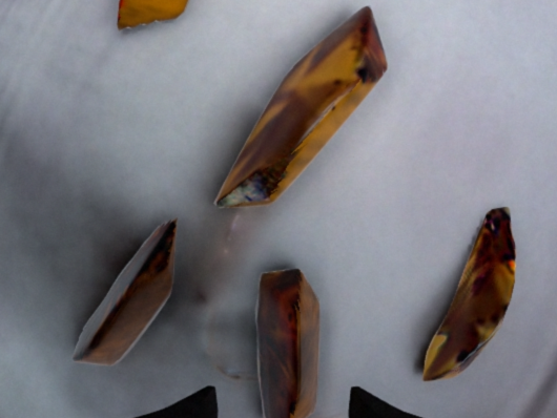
[INFO] Vertical direction from the tool axis to the spot at pixel 493,266 in wrist view: up
[INFO] jaws-to-spot at pixel 327,66 translation (cm; use signs: + is left and up and forward): -1.5, +11.9, +0.7
[INFO] Euclidean distance to the spot at pixel 456,296 from fingertips (cm): 8.7
[INFO] the spot at pixel 493,266 left or right of hand: right
